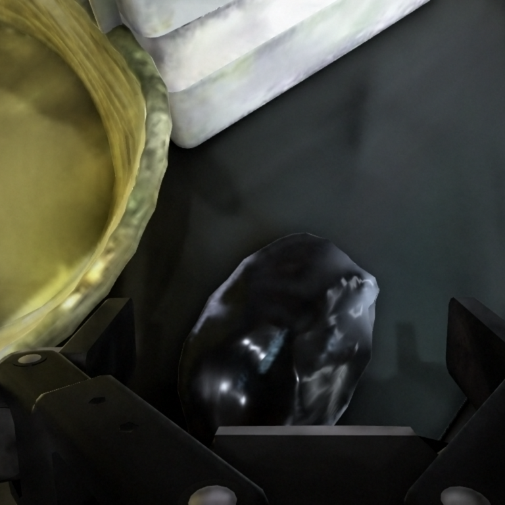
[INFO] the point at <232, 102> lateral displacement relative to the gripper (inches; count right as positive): -0.8
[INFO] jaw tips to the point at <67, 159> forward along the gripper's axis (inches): 2.7
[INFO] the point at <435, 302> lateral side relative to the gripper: right
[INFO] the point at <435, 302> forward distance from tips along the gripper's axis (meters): 0.040
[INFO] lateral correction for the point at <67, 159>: left
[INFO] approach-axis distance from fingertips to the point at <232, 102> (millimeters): 68
